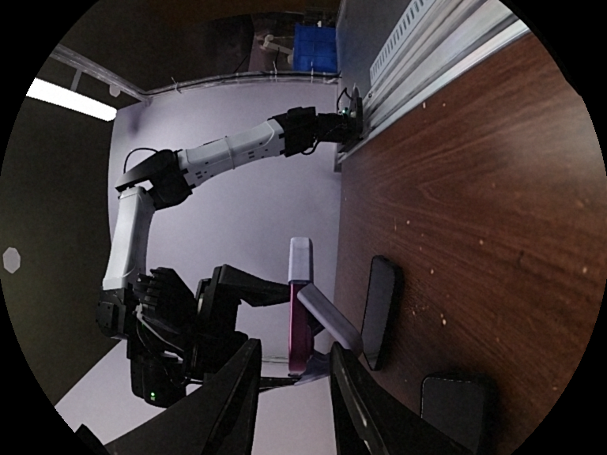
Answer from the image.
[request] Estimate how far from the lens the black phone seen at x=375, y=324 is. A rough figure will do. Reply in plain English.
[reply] Depth: 0.24 m.
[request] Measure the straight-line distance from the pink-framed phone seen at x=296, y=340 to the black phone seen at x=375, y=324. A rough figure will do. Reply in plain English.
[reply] Just about 0.21 m.
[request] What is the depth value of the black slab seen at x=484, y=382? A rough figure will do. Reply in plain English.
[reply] Somewhere near 0.06 m.
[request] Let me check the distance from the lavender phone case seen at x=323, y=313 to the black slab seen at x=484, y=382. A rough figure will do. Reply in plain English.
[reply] Somewhere around 0.11 m.
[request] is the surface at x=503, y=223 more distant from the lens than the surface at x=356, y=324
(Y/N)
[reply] N.
